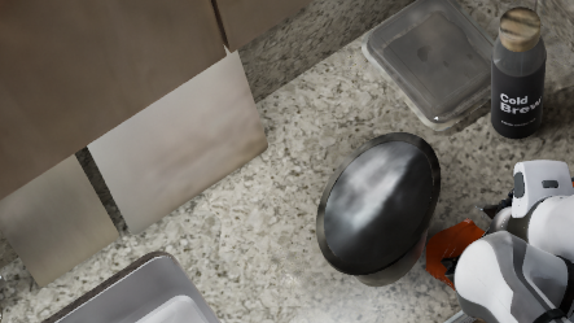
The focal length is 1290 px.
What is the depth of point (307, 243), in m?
1.798
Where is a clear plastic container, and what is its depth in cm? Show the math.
Location: (429, 36)
Endpoints: (399, 13), (478, 102)
Apparent size = sqrt((478 - 399)**2 + (102 - 13)**2) = 119 px
Real size ~ 17.8 cm
Depth = focal length * real size / apparent size = 1290 * 17.8 / 119 = 193.0 cm
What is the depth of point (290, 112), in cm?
189.5
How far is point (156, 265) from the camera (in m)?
1.862
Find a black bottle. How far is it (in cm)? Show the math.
Location: (516, 107)
Endpoints: (491, 86), (543, 86)
Apparent size = 543 - 491 = 52 px
Real size ~ 6.9 cm
Depth = focal length * real size / apparent size = 1290 * 6.9 / 52 = 171.2 cm
